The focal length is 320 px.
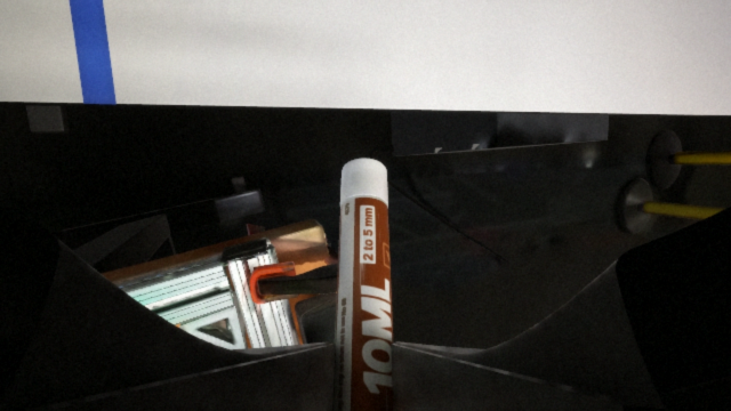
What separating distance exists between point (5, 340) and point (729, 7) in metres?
1.122

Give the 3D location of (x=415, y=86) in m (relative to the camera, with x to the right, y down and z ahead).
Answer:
(0.063, -0.152, 0.409)

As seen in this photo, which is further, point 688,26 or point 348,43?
point 688,26

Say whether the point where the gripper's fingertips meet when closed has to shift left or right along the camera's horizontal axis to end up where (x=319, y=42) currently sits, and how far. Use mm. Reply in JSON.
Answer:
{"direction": "left", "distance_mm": 50}

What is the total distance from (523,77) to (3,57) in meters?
0.576

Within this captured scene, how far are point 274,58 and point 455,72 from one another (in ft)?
0.772

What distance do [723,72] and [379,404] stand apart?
105.2 centimetres

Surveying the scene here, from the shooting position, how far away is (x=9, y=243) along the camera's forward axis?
1.4 centimetres

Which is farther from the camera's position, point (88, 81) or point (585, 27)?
point (585, 27)

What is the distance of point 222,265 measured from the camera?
0.824ft

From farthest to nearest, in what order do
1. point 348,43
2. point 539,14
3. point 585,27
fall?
point 585,27
point 539,14
point 348,43

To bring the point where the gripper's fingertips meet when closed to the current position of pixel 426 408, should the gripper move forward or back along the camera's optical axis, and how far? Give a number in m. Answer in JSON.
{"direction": "back", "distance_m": 0.047}

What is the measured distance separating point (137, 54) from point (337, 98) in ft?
0.633

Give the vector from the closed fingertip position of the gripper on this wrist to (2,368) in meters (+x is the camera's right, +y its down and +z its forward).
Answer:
(-0.026, -0.031, -0.069)

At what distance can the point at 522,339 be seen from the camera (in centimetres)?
2.2

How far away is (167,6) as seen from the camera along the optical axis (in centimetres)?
29.9

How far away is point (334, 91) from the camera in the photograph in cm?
36.9

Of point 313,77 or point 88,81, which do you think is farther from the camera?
point 313,77

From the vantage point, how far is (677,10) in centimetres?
61.2

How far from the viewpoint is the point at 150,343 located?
0.060ft

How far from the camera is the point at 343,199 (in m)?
0.114

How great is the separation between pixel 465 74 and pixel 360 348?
1.427 ft

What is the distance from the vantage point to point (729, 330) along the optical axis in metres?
0.022

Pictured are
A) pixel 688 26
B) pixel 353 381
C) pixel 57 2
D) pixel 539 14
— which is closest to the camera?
pixel 353 381

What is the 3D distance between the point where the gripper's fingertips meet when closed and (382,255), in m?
0.030

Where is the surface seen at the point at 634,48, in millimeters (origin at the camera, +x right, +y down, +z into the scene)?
(479, -280, 573)

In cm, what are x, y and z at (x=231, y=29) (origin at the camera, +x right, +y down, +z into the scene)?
(-13.4, -17.7, 32.1)
